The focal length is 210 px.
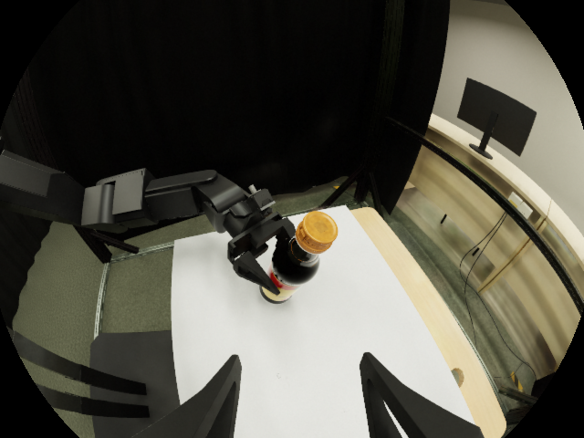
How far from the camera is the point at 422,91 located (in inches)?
35.31

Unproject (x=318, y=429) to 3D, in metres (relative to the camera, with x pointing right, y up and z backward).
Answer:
(0.041, -0.333, -0.212)

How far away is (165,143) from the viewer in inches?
40.05

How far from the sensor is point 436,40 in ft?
2.060

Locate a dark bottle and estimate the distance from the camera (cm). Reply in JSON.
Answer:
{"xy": [308, 242], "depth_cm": 21.0}

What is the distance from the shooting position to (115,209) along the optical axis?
31.3cm

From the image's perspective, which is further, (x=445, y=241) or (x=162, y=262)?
(x=445, y=241)

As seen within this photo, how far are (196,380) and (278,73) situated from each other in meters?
1.333

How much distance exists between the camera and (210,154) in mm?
1194

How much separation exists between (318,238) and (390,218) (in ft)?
5.087

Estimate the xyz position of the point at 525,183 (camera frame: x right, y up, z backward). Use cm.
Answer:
(148.0, 22.3, -72.3)

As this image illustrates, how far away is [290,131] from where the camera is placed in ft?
4.270

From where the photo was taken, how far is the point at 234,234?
0.326 metres

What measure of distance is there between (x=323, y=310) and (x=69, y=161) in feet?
5.076

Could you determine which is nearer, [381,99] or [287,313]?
[287,313]

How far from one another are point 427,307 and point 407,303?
0.071 metres

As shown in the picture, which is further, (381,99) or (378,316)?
(381,99)

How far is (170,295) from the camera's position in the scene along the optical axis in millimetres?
1032
